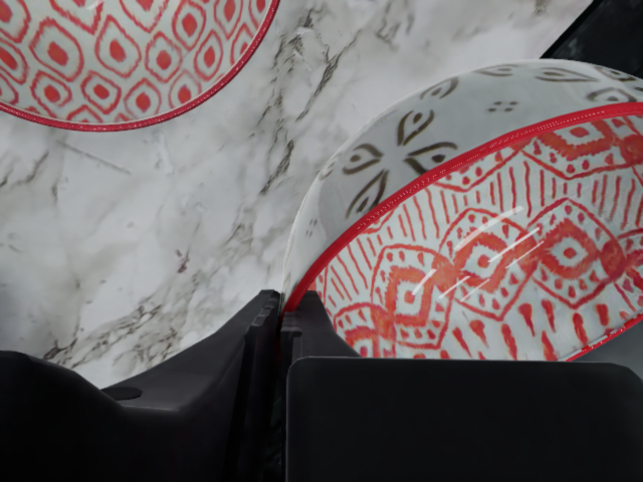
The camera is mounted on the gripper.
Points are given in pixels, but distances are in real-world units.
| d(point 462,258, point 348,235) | 10cm |
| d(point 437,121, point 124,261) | 22cm |
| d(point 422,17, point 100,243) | 18cm |
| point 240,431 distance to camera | 9cm |
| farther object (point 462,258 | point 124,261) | Point 124,261 |
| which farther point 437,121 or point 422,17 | Point 422,17 |
